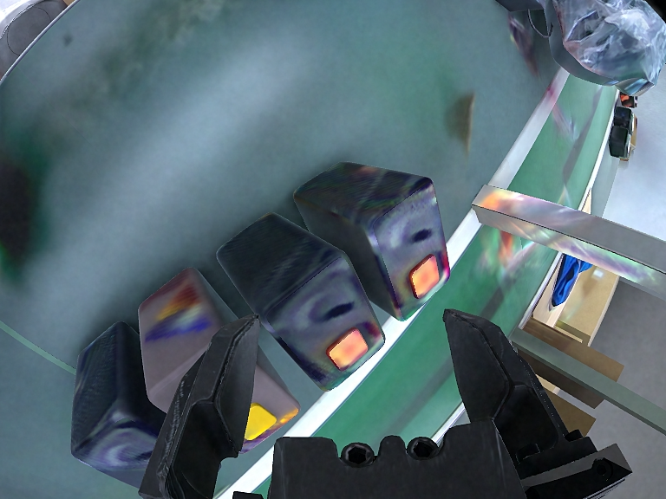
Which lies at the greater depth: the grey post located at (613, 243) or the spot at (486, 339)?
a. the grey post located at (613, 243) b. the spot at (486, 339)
a.
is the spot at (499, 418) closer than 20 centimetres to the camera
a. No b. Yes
b.
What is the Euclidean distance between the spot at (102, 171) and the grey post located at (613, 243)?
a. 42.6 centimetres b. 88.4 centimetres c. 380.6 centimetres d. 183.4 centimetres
a.
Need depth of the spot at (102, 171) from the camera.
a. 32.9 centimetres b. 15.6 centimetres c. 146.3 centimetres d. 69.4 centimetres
b.
